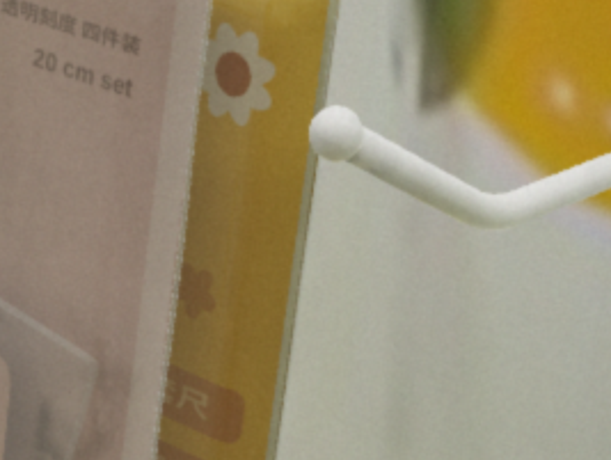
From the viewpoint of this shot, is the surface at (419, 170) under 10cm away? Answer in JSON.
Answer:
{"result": false}
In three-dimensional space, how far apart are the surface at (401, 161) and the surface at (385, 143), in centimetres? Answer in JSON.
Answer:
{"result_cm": 0.3}
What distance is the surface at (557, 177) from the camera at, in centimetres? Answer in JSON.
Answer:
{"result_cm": 26.3}
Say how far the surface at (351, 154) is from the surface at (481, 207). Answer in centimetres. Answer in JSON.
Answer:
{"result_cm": 2.3}
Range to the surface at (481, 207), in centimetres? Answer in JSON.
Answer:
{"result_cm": 25.0}
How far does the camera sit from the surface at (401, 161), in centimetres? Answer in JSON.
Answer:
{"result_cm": 23.7}
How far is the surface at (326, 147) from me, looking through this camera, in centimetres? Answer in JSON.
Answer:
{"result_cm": 22.9}
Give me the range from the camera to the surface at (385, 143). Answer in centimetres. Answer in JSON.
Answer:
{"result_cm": 23.5}
